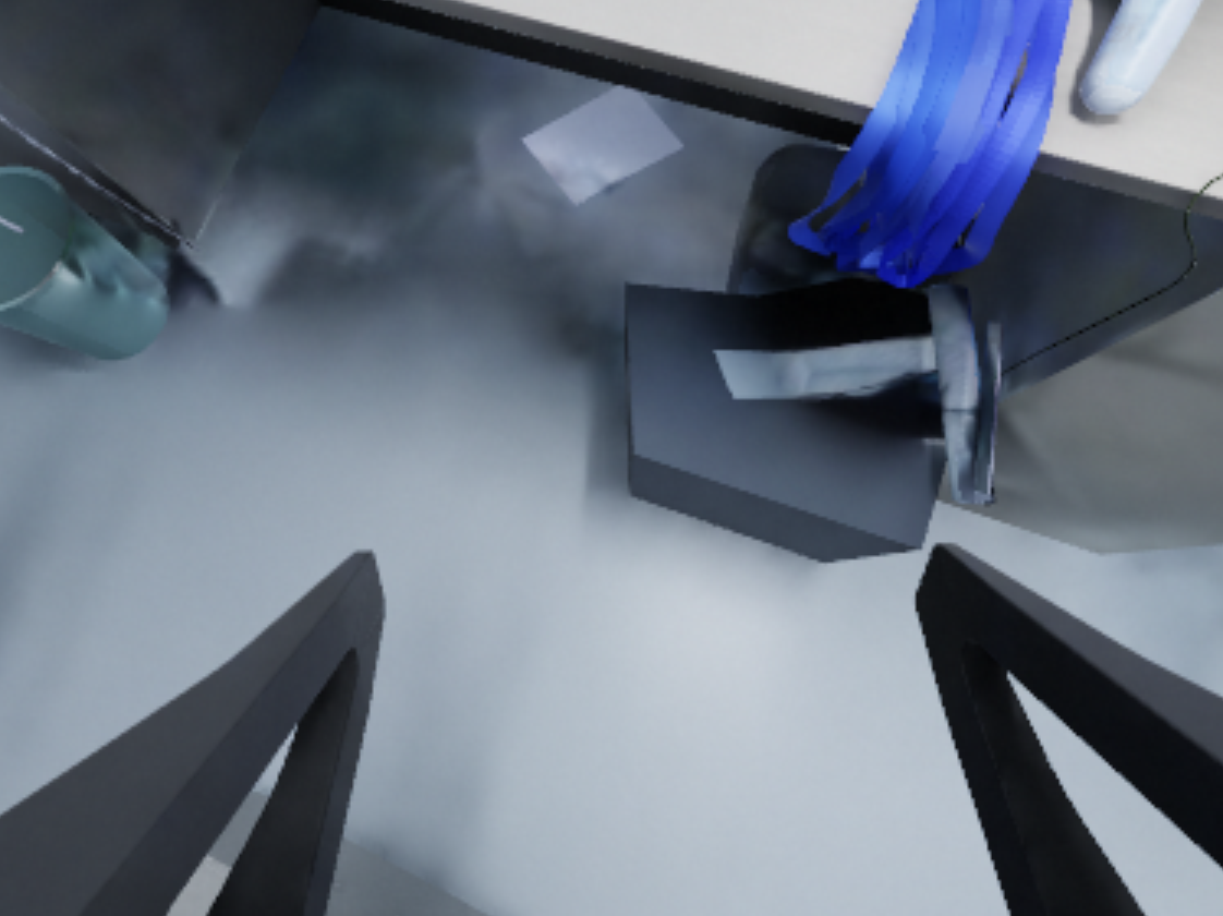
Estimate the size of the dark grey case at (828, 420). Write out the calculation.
True size ~ 34.8 cm
Opposite edges: (628, 420), (996, 420)
Size in pixels = 996 - 628 = 368 px
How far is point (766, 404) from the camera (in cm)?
75.8
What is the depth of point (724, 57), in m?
0.409
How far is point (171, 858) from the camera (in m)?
0.063
